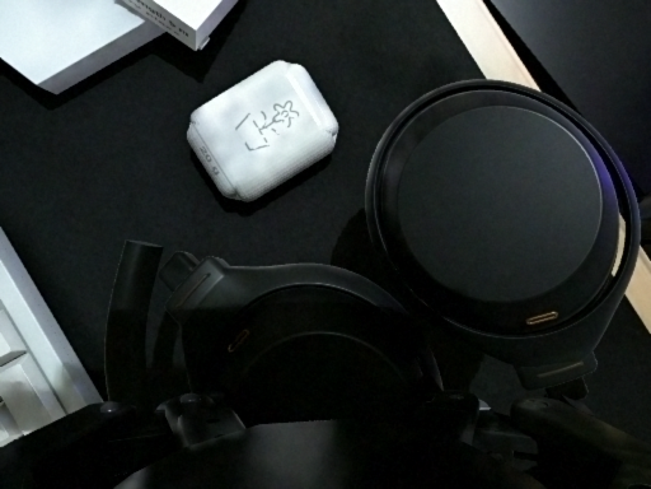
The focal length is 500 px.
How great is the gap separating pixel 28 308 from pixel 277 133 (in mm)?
143

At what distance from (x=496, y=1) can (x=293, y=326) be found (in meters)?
0.24

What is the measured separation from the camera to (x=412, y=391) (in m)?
0.15

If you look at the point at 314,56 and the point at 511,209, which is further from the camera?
the point at 314,56

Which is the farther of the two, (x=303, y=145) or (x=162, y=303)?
(x=162, y=303)

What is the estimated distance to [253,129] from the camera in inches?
9.00

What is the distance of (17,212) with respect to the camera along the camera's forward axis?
0.25m

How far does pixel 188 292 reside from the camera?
159 mm

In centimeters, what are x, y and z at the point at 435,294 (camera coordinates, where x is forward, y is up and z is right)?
(15.3, -1.5, 3.4)

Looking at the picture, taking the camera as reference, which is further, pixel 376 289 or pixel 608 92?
pixel 608 92

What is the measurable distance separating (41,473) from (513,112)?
0.14 metres

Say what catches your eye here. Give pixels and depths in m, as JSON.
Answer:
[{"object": "folded headphones", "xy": [518, 238], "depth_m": 0.139}, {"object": "white rounded block", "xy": [247, 134], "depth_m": 0.229}]

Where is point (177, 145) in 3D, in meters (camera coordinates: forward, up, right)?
(0.251, 0.049, -0.074)

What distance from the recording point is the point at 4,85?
24.9cm

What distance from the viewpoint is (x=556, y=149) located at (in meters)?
0.14

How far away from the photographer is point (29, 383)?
0.23m

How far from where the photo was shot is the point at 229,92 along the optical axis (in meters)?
0.23

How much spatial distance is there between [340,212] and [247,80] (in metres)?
0.08
